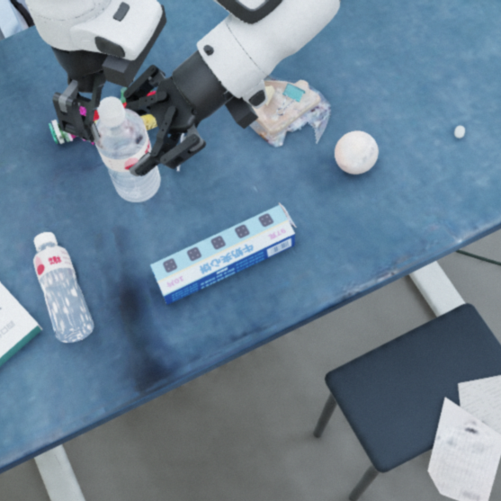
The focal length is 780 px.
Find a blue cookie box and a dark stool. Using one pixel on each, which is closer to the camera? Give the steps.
Blue cookie box: at (203, 266), depth: about 112.5 cm
Dark stool: at (405, 426), depth: about 132.0 cm
Comparison: 112.5 < 132.0
Answer: blue cookie box
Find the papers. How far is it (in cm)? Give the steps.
Location: (466, 468)
Edge pixels: (452, 499), (475, 417)
Apparent span = sqrt((475 - 452)^2 + (499 - 417)^2) = 85 px
Real span: about 14.1 cm
Depth = focal length * real span / apparent span = 780 * 14.1 / 85 = 129.4 cm
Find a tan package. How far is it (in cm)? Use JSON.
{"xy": [312, 111], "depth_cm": 122.4}
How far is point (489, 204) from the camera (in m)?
1.15
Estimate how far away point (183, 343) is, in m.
1.13
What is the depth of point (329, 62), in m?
1.28
